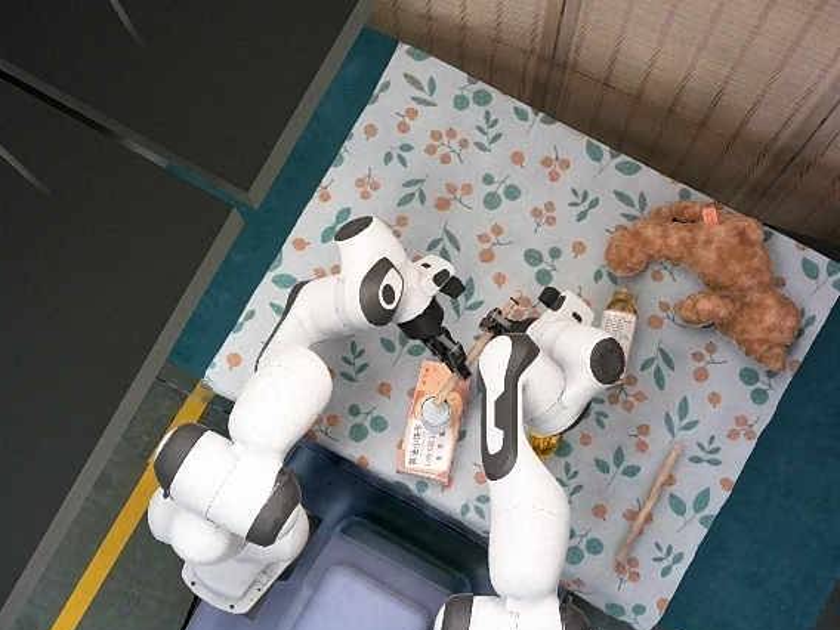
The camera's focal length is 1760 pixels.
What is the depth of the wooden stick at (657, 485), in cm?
308.7
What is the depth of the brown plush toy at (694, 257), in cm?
303.4
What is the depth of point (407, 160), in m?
3.19
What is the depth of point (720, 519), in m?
3.08
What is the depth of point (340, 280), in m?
2.68
